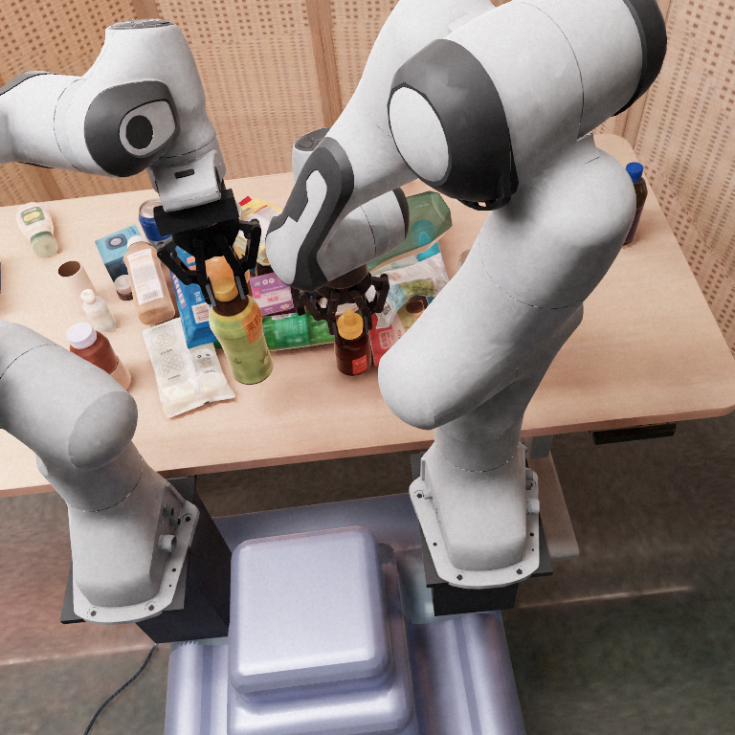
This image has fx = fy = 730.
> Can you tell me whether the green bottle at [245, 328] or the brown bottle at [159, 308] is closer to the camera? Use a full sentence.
From the camera's viewpoint, the closer of the green bottle at [245, 328] and the brown bottle at [159, 308] is the green bottle.
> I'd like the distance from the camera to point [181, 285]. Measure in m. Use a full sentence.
Along the camera's viewing axis, point [181, 285] is 1.26 meters out.
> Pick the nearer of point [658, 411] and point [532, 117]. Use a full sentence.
Looking at point [658, 411] and point [532, 117], the camera sits closer to point [532, 117].
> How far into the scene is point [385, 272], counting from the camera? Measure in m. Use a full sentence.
The camera is separated from point [385, 272] by 1.28 meters.
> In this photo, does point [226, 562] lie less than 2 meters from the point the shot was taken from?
Yes.
